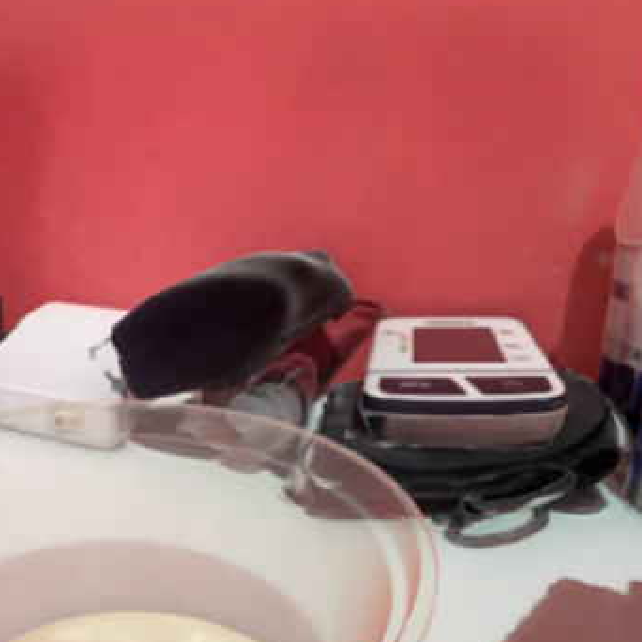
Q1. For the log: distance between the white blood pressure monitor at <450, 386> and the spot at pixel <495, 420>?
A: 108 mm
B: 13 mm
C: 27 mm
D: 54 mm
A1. C: 27 mm

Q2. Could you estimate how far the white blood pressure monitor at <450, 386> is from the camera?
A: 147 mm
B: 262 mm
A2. B: 262 mm

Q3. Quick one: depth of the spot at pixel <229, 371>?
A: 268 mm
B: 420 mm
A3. A: 268 mm

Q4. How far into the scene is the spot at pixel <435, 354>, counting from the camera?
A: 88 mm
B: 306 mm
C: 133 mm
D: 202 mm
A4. B: 306 mm

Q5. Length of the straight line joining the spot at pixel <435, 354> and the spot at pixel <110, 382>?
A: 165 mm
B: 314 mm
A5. A: 165 mm

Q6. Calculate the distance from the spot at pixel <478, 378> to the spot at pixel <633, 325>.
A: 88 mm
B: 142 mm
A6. A: 88 mm

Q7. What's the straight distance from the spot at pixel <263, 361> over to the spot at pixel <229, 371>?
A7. 17 mm.

